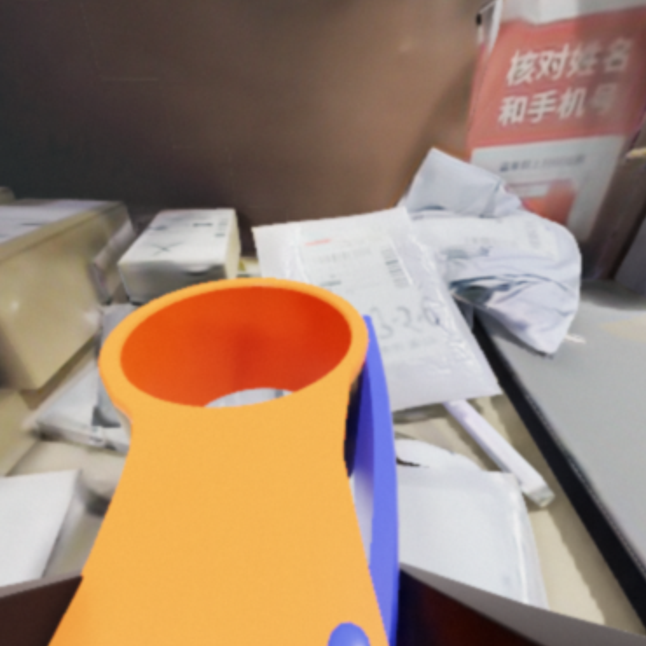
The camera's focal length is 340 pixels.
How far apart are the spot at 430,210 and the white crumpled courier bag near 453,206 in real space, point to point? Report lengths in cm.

2 centimeters

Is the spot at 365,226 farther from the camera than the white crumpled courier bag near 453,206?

no

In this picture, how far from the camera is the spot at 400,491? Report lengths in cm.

17 centimeters

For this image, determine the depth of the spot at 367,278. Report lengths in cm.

28 centimeters

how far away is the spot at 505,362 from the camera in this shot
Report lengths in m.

0.25 meters

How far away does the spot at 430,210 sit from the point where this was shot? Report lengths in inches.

14 inches

